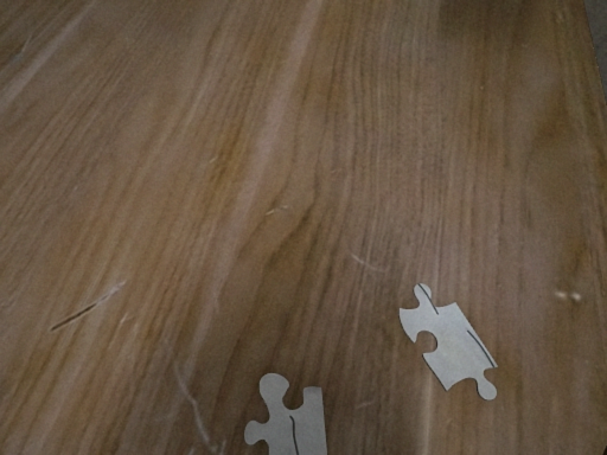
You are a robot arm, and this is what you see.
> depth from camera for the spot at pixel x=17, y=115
28.6 cm
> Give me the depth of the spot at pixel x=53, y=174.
26.1 cm
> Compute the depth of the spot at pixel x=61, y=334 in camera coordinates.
20.9 cm
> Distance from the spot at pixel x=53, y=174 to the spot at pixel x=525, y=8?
37.6 cm
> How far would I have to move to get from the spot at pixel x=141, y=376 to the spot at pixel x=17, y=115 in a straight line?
19.6 cm
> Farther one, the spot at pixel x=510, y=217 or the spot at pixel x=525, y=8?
the spot at pixel x=525, y=8
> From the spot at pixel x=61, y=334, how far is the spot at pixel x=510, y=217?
24.1 cm
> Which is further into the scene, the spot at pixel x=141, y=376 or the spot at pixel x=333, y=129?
the spot at pixel x=333, y=129
